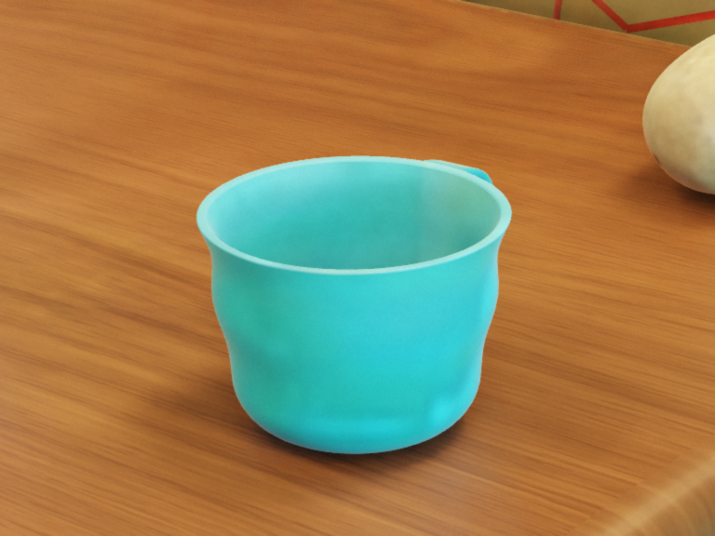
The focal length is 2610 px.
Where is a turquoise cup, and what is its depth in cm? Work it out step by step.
Location: (387, 332)
Edges: (214, 305), (496, 305)
Size in the image = 496 − 214 = 282 px
Actual size ≈ 5.2 cm
Distance = focal length × actual size ÷ size in the image = 2610 × 5.2 ÷ 282 = 48.1 cm
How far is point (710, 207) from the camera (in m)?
0.593
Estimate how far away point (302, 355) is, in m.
0.470
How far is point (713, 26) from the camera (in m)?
0.704
